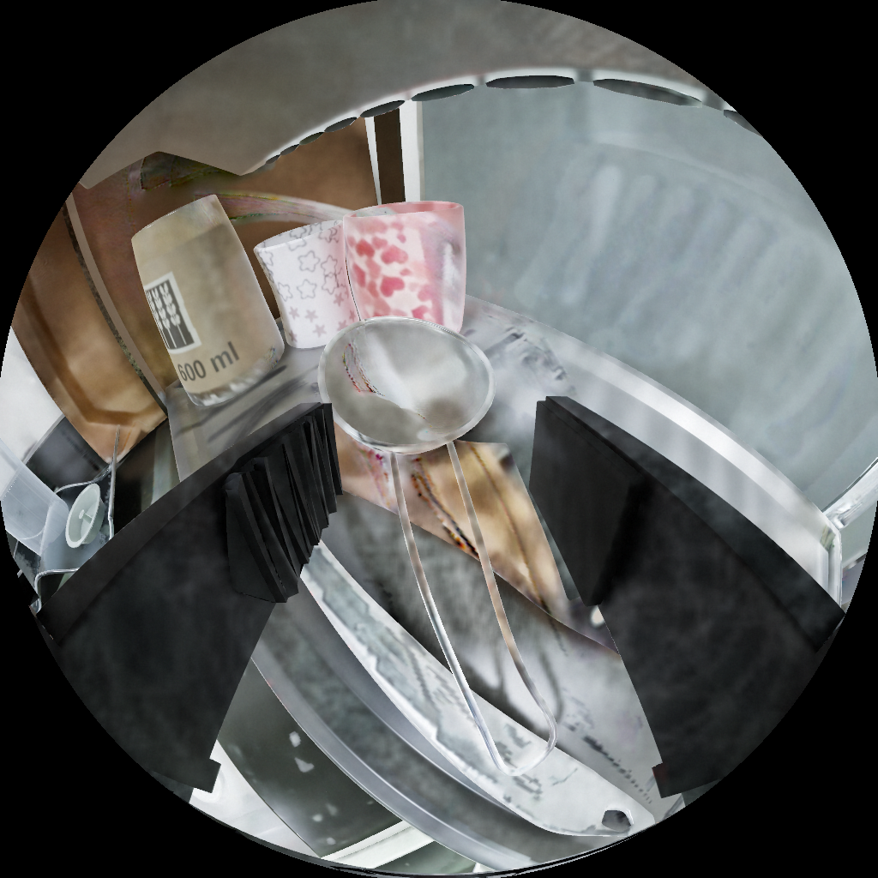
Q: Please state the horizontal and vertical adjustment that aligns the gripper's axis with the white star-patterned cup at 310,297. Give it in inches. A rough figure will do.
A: 3 inches to the left; 2 inches up.
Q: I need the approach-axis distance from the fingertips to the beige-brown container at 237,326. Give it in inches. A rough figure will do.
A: 4 inches.
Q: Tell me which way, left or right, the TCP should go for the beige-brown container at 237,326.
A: Left.
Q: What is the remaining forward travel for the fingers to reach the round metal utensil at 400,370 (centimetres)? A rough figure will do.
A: 8 centimetres.
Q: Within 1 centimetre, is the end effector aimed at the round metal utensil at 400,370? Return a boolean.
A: False
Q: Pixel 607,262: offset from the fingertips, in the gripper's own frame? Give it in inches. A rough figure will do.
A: 6 inches to the right; 4 inches up; 7 inches forward.
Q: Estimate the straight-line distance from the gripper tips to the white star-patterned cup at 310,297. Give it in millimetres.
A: 160 millimetres.
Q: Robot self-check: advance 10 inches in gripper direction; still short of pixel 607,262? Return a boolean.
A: False
